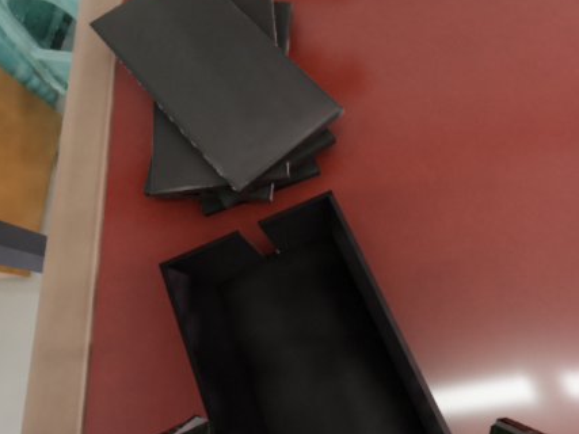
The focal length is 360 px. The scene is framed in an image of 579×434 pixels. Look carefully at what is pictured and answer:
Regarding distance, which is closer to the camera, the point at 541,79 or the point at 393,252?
the point at 393,252

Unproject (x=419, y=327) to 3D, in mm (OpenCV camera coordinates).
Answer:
(87, 73, 224)

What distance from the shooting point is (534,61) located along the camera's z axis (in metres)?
0.272

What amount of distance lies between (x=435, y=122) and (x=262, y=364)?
0.216 metres

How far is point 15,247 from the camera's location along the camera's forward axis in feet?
1.868

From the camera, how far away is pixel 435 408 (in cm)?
14.6

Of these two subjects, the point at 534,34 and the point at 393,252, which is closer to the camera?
the point at 393,252

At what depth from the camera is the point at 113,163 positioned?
0.294 m

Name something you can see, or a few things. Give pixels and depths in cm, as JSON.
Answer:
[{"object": "flat black slab", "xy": [182, 72], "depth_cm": 25.6}]

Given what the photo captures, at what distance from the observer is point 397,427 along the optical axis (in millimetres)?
207

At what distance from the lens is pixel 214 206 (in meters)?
0.264

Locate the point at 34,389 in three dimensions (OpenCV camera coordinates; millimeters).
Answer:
(-160, 111, 256)

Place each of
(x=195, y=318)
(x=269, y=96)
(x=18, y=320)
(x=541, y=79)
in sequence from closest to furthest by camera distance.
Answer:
(x=195, y=318) < (x=269, y=96) < (x=541, y=79) < (x=18, y=320)

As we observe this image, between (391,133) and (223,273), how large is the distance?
161 millimetres

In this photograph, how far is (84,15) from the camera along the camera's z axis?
0.352 metres

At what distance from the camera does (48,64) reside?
3.820 feet

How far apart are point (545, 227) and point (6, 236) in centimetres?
65.8

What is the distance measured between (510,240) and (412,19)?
20.7 cm
